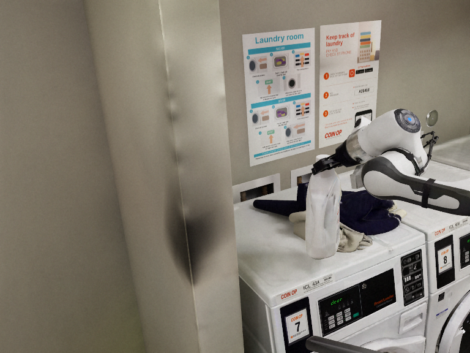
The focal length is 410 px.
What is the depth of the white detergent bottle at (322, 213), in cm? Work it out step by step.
Physical size ≈ 10.3 cm
Edge pixels: (306, 213), (339, 214)
Size in the image = √((339 − 306)² + (214 − 213)²) = 33 px
Depth = focal length × physical size ÷ size in the image = 410 × 10.3 ÷ 33 = 128.0 cm
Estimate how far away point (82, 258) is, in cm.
168.5
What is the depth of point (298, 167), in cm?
216.0
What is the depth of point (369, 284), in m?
1.42
